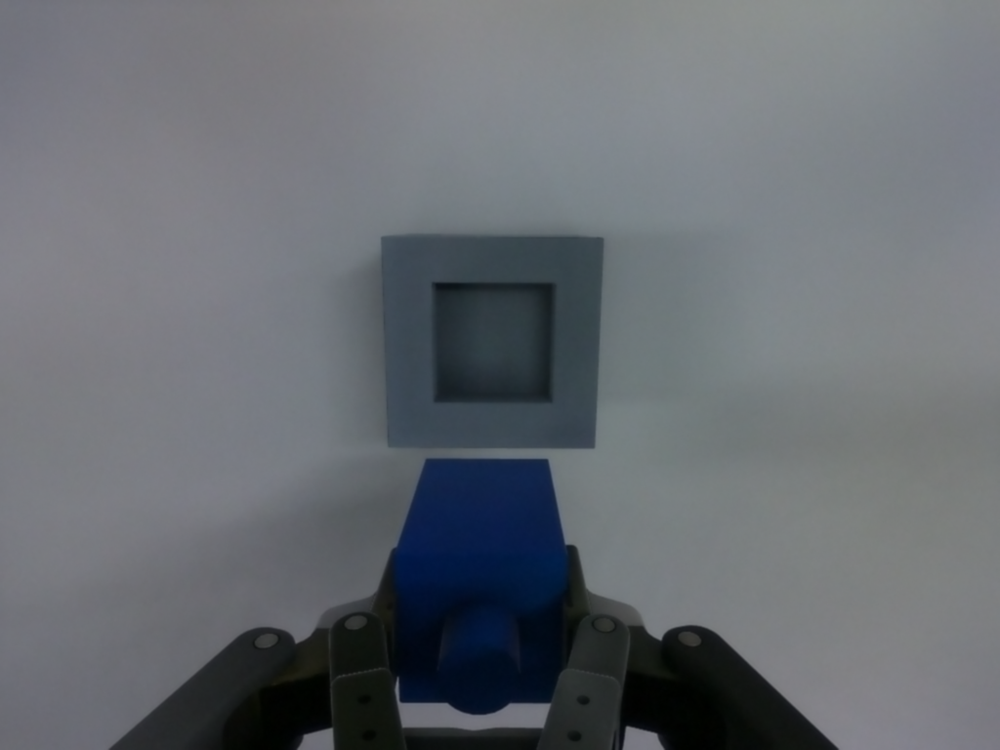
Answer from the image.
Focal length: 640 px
- Can the hand, opened 5.1cm, get around the grey hollow block at x=506, y=369?
- No
- please estimate depth for the blue block at x=497, y=544
- 16.8cm
- How far away does the grey hollow block at x=506, y=369 sit from the point where this was shot?
- 28.8cm
